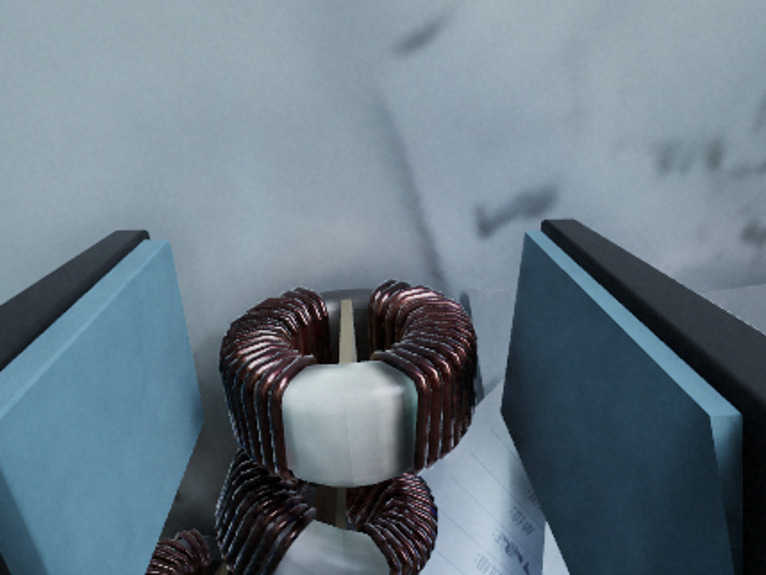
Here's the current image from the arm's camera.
(1) Tool tip moves 1cm along its heading. Still short of the spot at pixel (311, 211) afterwards? Return a boolean.
Solution: True
